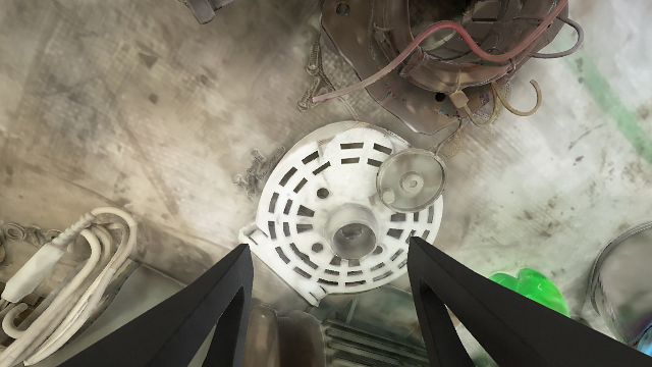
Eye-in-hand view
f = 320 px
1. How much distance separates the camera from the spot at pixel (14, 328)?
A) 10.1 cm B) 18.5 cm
B
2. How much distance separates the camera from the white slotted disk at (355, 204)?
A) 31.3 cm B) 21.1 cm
B
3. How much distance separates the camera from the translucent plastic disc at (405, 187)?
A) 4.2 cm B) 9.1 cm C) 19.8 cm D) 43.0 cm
C
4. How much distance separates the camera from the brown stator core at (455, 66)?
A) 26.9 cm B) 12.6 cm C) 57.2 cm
B
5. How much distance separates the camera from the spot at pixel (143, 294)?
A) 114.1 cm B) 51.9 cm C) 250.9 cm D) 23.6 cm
D
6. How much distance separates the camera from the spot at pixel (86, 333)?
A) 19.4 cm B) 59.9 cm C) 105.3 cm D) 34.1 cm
A
